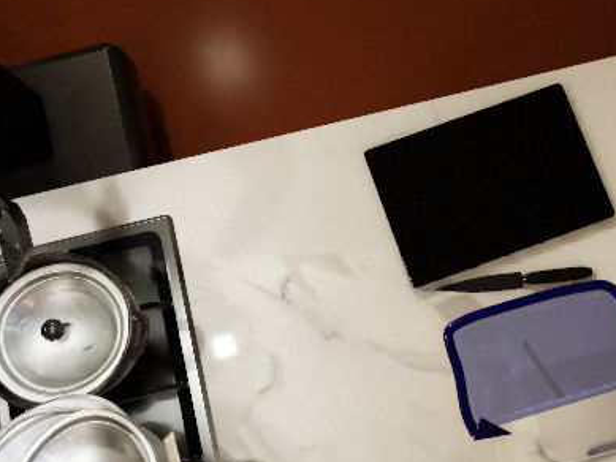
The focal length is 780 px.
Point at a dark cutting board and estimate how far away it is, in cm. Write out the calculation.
Pixel: (431, 176)
Edge pixels: (388, 220), (588, 147)
Span in pixels = sqrt((588 - 388)^2 + (220 - 147)^2) = 213 px
Physical span: about 32.9 cm
Distance from the camera = focal length * physical span / span in pixels = 780 * 32.9 / 213 = 120.5 cm
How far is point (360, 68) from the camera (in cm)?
218.6
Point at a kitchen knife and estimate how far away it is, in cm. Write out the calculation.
Pixel: (501, 285)
Edge pixels: (434, 289), (592, 272)
Span in pixels = sqrt((592 - 434)^2 + (289 - 272)^2) = 159 px
Physical span: about 23.8 cm
Distance from the camera = focal length * physical span / span in pixels = 780 * 23.8 / 159 = 116.8 cm
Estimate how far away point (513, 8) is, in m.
2.213
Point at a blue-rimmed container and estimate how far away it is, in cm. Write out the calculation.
Pixel: (562, 358)
Edge pixels: (526, 296), (559, 406)
Span in pixels = sqrt((559 - 526)^2 + (406 - 296)^2) = 115 px
Physical span: about 15.9 cm
Distance from the camera = focal length * physical span / span in pixels = 780 * 15.9 / 115 = 107.8 cm
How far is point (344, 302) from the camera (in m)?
1.172
